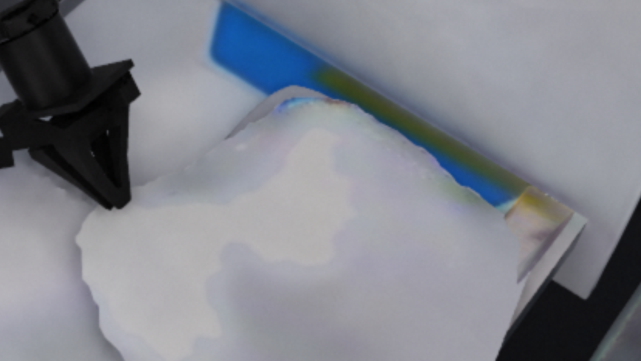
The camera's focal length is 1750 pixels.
what depth is the spot at pixel x=442, y=209 at

4.6 ft

what depth is the spot at pixel x=263, y=296 at

4.3 ft

what depth is the spot at pixel x=222, y=158 at

4.5 ft

what depth is the spot at pixel x=273, y=189 at

4.5 ft

what depth is the spot at pixel x=189, y=344 at

4.2 ft

